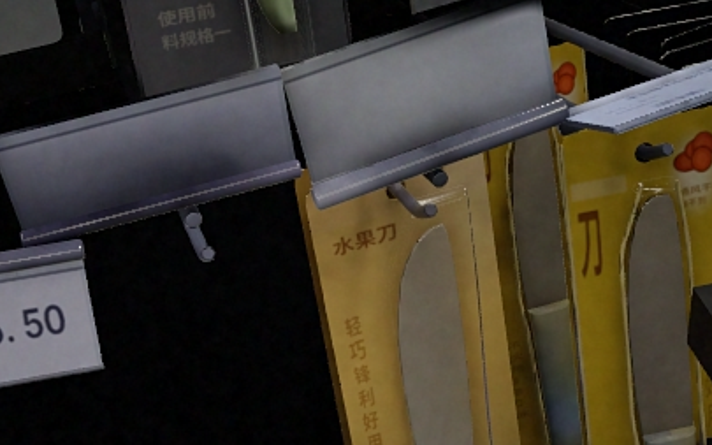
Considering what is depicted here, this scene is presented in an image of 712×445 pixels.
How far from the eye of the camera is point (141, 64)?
476 millimetres

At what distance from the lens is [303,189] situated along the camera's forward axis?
0.501 meters

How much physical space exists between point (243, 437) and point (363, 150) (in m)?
0.570

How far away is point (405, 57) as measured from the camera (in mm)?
387

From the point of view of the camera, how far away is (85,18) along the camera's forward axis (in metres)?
0.744

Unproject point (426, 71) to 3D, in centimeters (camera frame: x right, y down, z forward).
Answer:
(2.2, -4.7, 39.2)

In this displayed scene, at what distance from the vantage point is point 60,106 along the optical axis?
2.655 feet

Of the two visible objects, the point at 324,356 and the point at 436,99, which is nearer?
the point at 436,99

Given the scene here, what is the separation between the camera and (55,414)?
88.2cm

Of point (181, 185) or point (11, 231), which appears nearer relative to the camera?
point (181, 185)

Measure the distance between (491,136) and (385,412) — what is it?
170 millimetres

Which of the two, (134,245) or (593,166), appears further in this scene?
(134,245)

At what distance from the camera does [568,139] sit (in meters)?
0.474

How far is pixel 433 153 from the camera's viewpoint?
39.8 centimetres

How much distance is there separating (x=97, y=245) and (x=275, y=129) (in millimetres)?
495

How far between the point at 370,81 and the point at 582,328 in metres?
0.165

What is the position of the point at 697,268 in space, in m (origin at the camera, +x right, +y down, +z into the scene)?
(0.135, 0.018, 0.499)
